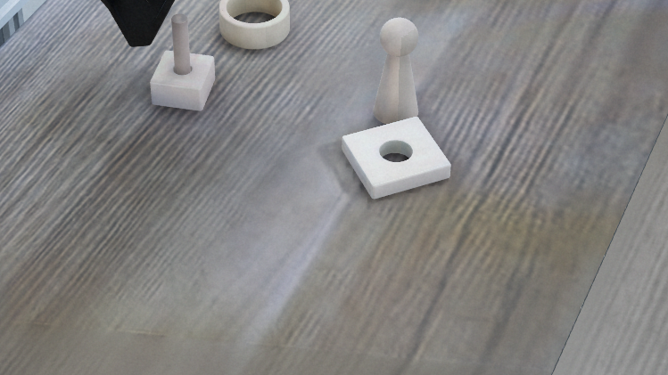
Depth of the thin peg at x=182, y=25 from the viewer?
Around 866 mm.
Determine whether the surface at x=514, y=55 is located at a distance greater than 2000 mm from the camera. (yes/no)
no
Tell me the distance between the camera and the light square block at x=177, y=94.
The camera is 883 mm from the light square block at x=177, y=94.
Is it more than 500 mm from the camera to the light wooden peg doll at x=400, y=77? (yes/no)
yes
